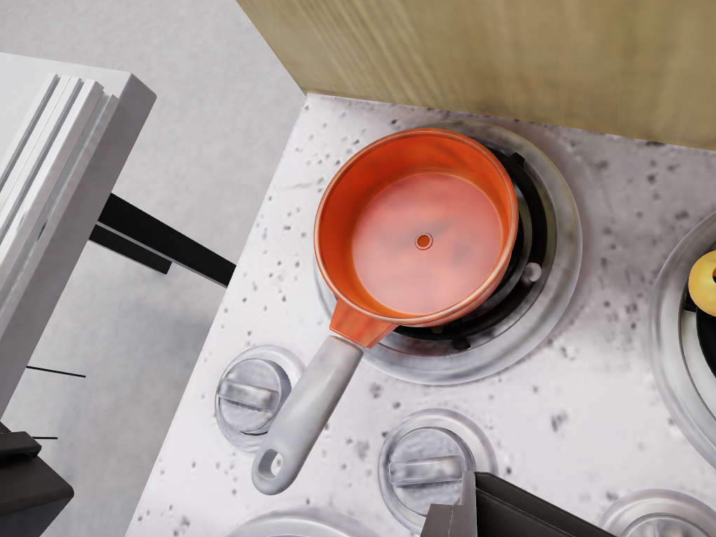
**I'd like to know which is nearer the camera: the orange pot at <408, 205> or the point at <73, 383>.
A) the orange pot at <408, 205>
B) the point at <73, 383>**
A

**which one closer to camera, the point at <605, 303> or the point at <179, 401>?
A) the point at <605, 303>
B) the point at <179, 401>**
A

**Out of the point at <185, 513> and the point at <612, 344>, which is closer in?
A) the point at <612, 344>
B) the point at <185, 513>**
A

